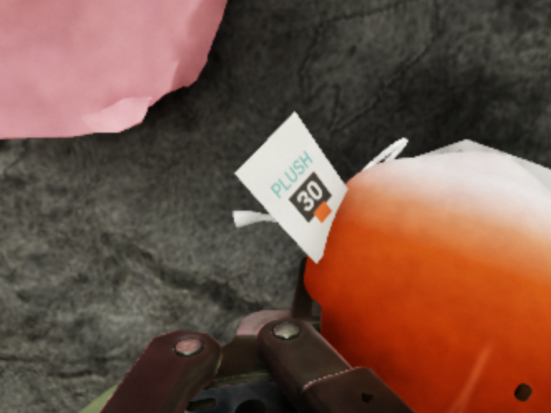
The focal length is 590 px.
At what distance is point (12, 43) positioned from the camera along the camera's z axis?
0.157 m

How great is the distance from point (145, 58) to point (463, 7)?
105mm

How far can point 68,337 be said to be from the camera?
0.816ft

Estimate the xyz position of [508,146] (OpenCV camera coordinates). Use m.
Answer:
(0.084, -0.022, 0.207)

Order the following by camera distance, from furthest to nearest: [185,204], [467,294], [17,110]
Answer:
[185,204]
[17,110]
[467,294]

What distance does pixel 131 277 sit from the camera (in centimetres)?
23.9

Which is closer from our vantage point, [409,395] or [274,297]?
[409,395]

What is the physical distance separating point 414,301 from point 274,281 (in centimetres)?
12.2

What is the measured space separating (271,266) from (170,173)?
0.052 metres

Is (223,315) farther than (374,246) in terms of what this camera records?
Yes

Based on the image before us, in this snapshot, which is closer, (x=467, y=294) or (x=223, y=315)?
(x=467, y=294)

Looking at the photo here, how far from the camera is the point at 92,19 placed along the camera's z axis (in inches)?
6.52

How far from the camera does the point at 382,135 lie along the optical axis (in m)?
0.211

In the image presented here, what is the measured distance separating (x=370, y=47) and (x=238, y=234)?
0.279 feet

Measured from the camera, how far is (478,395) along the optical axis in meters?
0.113

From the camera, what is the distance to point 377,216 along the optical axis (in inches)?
4.85

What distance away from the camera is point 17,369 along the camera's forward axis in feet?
0.839

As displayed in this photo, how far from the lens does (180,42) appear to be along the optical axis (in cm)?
18.2

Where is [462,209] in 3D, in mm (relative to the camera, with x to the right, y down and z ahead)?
(38, 1, 118)

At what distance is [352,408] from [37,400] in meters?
0.217

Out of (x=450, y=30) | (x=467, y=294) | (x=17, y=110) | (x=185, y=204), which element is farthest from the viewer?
(x=185, y=204)

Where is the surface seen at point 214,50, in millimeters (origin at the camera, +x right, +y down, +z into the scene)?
(-21, -54, 206)

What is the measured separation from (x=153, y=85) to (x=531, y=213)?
0.118m
